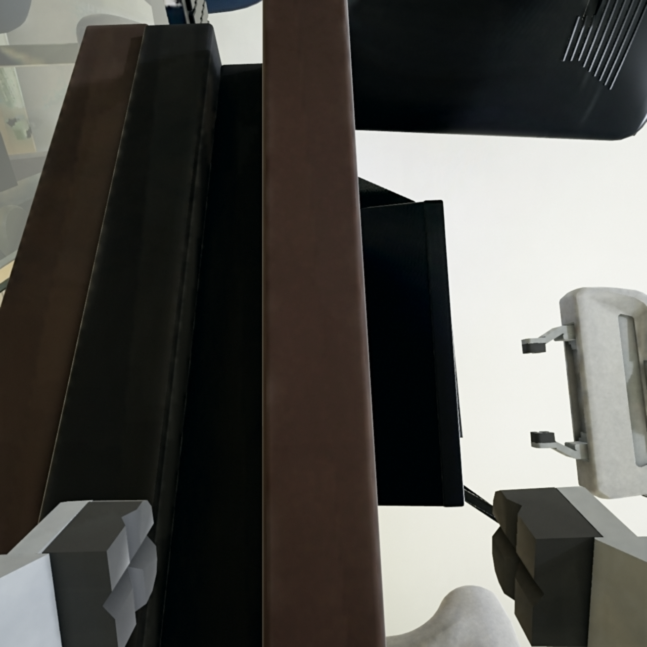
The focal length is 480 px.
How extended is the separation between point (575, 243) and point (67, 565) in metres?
1.723

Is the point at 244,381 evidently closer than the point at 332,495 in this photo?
No

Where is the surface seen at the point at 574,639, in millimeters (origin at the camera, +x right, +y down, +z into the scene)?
(37, 47, 71)

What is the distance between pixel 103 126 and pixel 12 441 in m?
0.151

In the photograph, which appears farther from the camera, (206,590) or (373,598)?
(206,590)

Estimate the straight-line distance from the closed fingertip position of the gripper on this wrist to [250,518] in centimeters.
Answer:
8.2

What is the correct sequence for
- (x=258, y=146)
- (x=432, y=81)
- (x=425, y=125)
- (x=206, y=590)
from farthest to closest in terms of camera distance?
(x=425, y=125) > (x=432, y=81) > (x=258, y=146) > (x=206, y=590)

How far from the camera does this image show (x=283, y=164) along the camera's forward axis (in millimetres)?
140

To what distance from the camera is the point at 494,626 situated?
0.691 metres

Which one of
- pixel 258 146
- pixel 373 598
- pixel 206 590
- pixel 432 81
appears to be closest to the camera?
pixel 373 598

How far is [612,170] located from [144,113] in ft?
5.231

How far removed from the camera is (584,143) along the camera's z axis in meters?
1.421

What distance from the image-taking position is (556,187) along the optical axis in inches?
57.95

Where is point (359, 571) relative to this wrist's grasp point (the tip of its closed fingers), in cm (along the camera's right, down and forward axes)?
(0.8, 2.0, 2.2)

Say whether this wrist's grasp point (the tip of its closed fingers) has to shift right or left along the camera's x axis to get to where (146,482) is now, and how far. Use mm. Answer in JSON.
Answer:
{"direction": "left", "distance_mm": 56}

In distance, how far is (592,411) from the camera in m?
0.455

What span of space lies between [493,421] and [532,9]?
167.2 cm

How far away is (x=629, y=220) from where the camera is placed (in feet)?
4.972

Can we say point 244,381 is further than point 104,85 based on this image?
No

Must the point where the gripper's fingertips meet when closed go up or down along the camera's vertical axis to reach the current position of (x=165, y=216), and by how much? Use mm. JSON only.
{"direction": "up", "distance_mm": 82}

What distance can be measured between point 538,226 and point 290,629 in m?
1.612

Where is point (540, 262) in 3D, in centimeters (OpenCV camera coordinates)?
(70.2, -19.8, 156.7)

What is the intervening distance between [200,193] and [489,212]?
56.33 inches

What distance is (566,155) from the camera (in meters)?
1.435

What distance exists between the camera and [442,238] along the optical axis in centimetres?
47.4

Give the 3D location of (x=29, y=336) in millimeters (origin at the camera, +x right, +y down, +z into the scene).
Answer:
(-111, 5, 182)

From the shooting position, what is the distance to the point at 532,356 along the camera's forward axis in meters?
1.706
